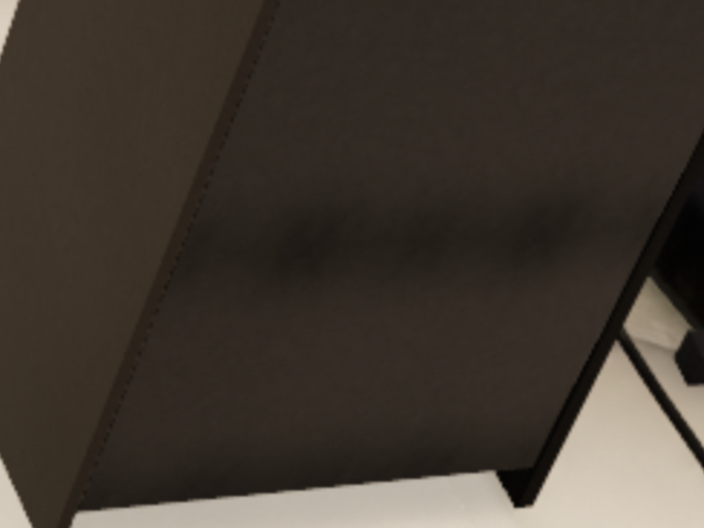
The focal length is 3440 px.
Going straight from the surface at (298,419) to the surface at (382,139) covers 0.23 meters.
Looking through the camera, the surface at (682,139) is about 2.04 meters away.
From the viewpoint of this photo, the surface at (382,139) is 1.92 meters away.
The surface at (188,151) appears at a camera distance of 1.89 meters.
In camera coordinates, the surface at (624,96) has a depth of 1.98 meters.
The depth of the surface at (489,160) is 1.98 meters.
